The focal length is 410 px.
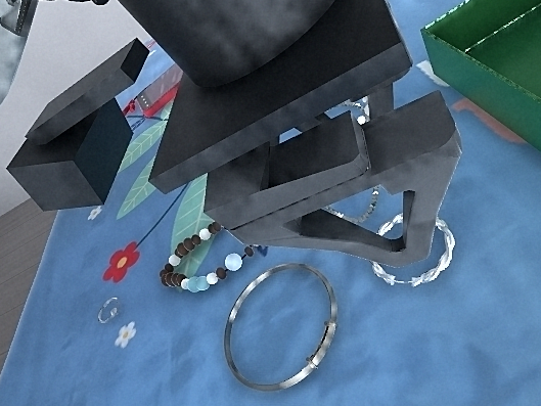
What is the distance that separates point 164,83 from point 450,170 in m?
0.493

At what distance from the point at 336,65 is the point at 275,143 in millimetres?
47

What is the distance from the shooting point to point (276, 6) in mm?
93

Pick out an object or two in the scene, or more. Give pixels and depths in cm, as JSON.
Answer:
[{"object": "silver hoop earring", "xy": [444, 264], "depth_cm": 18.7}, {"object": "thin silver bangle", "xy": [320, 351], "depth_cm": 19.4}, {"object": "bead bracelet", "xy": [170, 278], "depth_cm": 28.3}]

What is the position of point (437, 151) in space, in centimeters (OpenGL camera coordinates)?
(3.8, 1.2, -9.3)

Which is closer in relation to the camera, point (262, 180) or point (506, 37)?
point (262, 180)

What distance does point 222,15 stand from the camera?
0.305ft

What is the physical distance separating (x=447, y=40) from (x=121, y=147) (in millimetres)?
211

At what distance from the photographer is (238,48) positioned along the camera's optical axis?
9.9 centimetres

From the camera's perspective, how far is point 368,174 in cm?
10.0

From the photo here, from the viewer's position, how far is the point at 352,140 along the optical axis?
3.97 inches

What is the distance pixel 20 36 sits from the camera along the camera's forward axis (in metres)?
0.315

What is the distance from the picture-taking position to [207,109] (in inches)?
4.17

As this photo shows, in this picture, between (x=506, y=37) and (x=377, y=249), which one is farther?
(x=506, y=37)

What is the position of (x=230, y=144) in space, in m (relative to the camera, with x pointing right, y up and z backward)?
(-0.009, 0.013, -0.092)

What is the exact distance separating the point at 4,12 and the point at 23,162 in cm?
22.7

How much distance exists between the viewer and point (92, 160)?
148mm

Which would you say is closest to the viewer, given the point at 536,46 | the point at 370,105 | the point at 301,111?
the point at 301,111
